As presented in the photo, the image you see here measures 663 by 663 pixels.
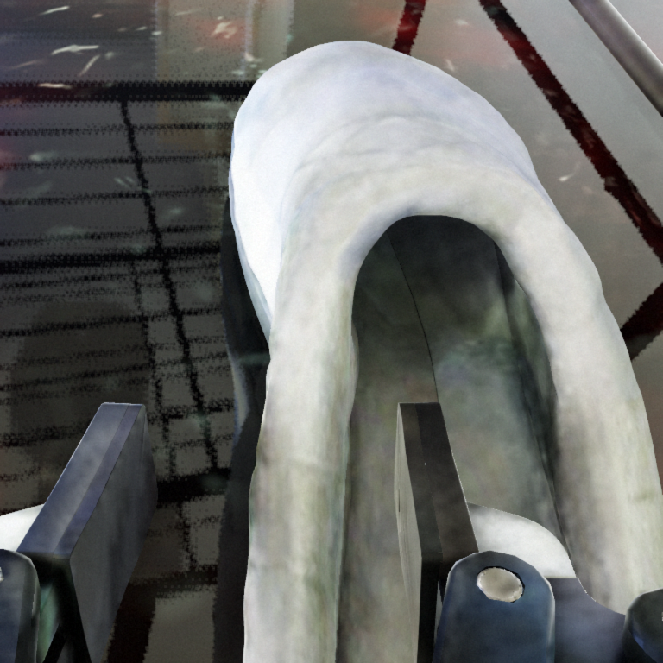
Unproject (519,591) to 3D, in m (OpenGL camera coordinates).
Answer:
(0.021, -0.029, -0.075)

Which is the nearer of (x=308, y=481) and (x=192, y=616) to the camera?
(x=308, y=481)

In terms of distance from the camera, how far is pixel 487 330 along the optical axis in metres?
0.191

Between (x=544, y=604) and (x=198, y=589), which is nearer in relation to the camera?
(x=544, y=604)

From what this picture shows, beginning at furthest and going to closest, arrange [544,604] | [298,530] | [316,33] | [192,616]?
[316,33], [192,616], [298,530], [544,604]

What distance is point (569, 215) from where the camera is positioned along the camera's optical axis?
26.3 cm

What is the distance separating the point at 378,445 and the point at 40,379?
0.091 metres

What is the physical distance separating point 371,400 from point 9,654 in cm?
10.6

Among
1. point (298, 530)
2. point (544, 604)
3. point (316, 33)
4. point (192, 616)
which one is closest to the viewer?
point (544, 604)

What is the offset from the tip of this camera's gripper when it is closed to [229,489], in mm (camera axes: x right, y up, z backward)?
(-16, -20, -49)

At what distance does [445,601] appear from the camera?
0.075 m

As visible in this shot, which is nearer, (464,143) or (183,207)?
(464,143)

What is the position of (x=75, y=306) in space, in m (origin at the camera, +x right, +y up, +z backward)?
(-0.072, 0.007, -0.193)

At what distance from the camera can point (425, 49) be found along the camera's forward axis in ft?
1.011

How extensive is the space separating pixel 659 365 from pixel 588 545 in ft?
0.367

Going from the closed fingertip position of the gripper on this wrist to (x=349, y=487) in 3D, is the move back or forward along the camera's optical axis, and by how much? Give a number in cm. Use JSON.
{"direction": "forward", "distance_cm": 2.6}

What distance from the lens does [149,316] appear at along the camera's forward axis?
0.197 meters

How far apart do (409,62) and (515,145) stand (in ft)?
0.148

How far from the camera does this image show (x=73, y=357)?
0.604 feet

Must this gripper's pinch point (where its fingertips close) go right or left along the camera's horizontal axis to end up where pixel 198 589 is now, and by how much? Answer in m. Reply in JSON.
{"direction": "left", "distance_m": 0.020}

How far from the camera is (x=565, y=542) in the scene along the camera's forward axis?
0.504ft

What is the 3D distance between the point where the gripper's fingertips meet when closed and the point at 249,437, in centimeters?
6.0

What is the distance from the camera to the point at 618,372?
0.136m

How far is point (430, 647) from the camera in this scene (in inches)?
3.56

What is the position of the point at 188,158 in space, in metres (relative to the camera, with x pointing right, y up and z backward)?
(-0.049, 0.060, -0.237)

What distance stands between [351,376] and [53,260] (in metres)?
0.116

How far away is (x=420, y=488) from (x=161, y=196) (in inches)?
6.29
